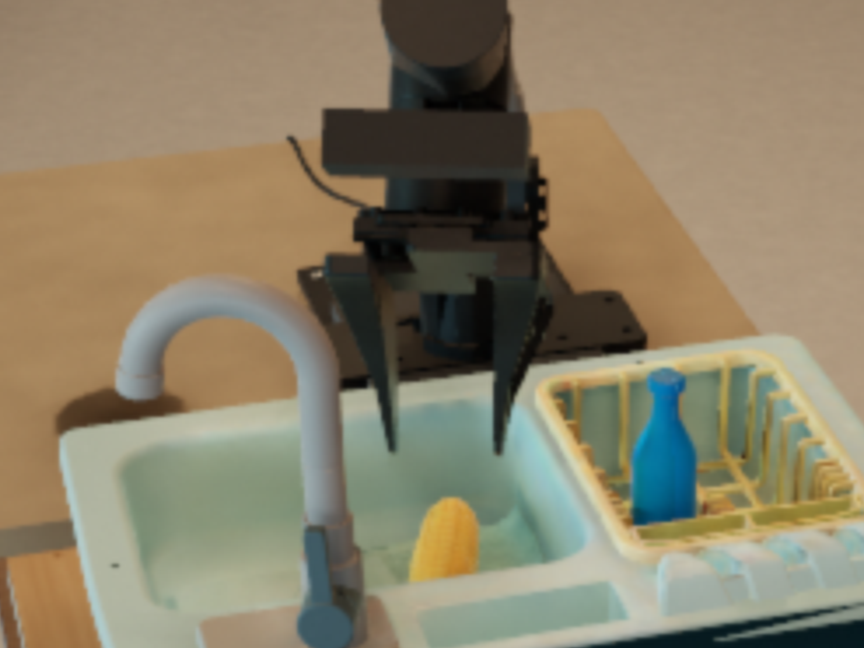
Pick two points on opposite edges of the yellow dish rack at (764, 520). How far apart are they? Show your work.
Physical size ≈ 13.3 cm
Edge pixels: (574, 474), (832, 432)
Apparent size = √((832 − 574)² + (474 − 432)²) = 261 px
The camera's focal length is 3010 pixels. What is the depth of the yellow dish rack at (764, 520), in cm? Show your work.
Distance = focal length × physical size ÷ apparent size = 3010 × 13.3 ÷ 261 = 153.4 cm
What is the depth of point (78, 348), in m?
1.817
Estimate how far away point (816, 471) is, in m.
1.466
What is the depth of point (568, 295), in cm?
182.9
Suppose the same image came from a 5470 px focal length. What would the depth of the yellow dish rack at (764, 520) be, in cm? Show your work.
Distance = focal length × physical size ÷ apparent size = 5470 × 13.3 ÷ 261 = 278.7 cm
